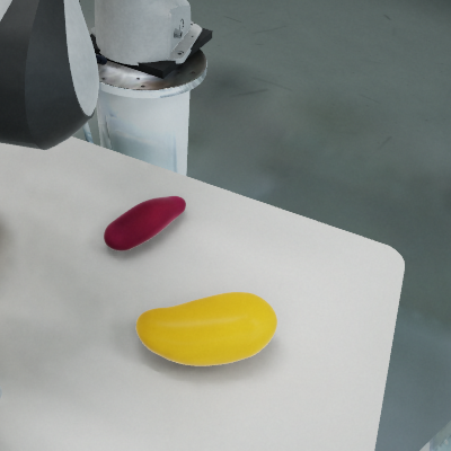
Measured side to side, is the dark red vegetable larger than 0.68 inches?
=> Yes
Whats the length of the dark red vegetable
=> Around 4.3 inches
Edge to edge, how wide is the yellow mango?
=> Around 2.5 inches
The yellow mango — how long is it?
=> Around 4.8 inches
